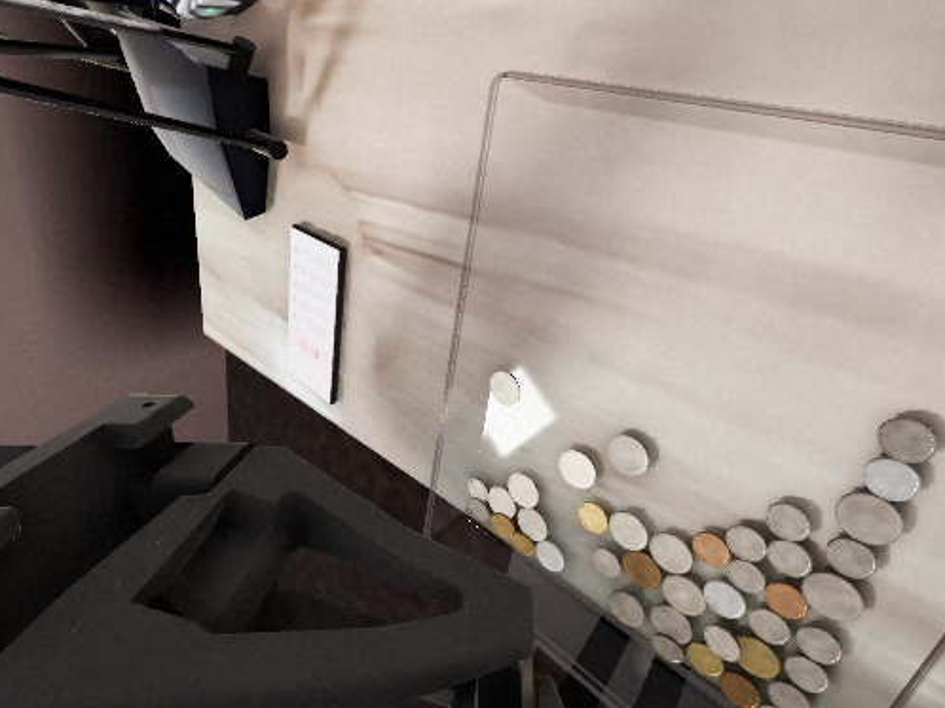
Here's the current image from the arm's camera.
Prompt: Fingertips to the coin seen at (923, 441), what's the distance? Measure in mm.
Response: I'd put it at 192 millimetres.

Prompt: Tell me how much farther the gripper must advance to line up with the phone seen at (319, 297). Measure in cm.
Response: Approximately 32.5 centimetres.

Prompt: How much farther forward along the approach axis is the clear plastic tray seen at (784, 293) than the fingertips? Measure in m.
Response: 0.129 metres in the pointing direction.

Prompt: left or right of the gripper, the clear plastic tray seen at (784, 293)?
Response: That's right.

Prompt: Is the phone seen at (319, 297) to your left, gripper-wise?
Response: yes

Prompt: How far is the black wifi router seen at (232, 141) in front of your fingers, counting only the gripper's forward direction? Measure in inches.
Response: I'd say 12.0 inches.

